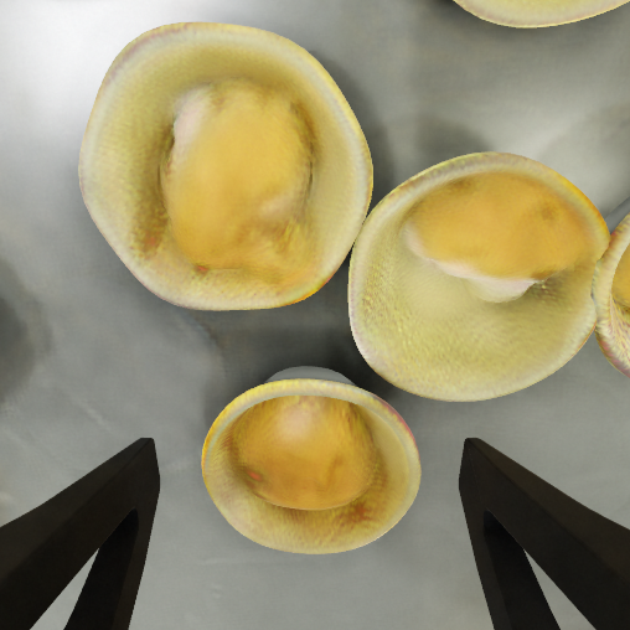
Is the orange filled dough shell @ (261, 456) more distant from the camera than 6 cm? Yes
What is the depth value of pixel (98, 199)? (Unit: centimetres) 8.9
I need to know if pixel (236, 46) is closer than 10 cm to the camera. Yes
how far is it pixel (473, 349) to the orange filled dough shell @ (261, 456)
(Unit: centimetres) 5.6
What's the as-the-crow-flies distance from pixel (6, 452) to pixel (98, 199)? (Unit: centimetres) 9.4
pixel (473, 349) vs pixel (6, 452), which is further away pixel (6, 452)
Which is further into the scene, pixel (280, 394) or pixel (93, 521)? pixel (280, 394)
